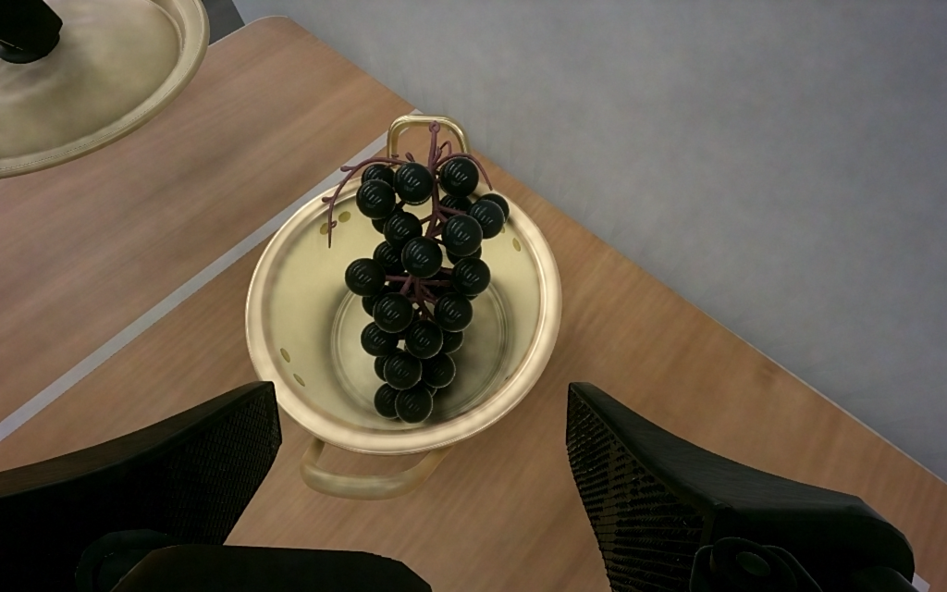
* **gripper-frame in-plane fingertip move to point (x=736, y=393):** 0.184 meters to the right; 0.070 meters down.
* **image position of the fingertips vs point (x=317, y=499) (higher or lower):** Higher.
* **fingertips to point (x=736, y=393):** 0.235 meters.
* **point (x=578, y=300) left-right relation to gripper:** Right.
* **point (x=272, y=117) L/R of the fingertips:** Left.
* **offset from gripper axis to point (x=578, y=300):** 0.091 meters to the right; 0.020 meters down.
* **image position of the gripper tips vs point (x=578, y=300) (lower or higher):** Lower.
